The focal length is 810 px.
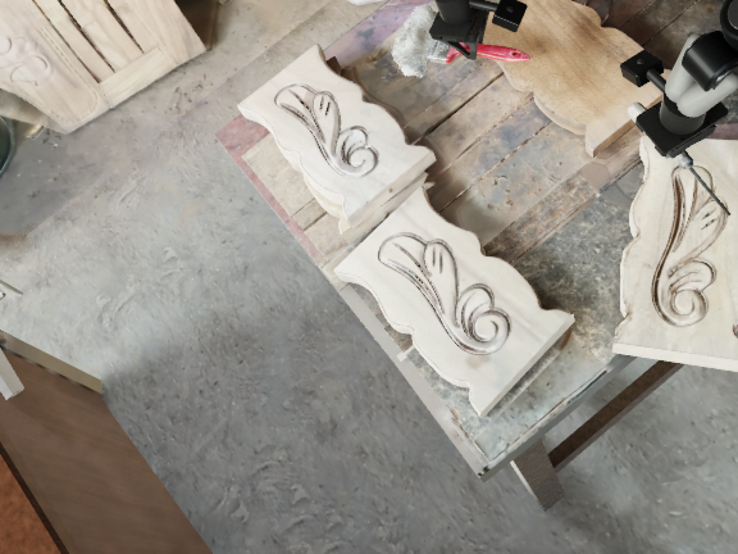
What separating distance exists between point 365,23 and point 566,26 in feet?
1.260

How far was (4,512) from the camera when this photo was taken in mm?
1451

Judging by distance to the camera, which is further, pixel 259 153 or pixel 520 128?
pixel 259 153

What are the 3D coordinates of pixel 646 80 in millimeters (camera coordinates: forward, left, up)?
(1064, -369, 262)

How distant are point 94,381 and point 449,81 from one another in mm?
1409

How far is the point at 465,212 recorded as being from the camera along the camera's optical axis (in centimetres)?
130.3

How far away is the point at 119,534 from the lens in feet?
5.469

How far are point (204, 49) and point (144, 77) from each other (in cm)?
21.8

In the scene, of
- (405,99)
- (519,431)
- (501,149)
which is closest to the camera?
(519,431)

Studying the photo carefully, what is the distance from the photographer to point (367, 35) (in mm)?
1512

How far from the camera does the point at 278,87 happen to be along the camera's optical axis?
56.32 inches

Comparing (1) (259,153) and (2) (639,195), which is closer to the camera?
(2) (639,195)

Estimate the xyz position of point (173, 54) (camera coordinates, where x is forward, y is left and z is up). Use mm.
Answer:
(2708, 639, 729)

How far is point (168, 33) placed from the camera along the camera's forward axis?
2.670 m

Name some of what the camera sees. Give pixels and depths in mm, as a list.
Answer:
- red handled brush (413,49): 1358 mm
- carved wooden panel (450,293): 1210 mm

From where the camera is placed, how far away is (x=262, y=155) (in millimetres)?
1459

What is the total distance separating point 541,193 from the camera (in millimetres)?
1278

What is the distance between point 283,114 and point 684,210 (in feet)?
2.214
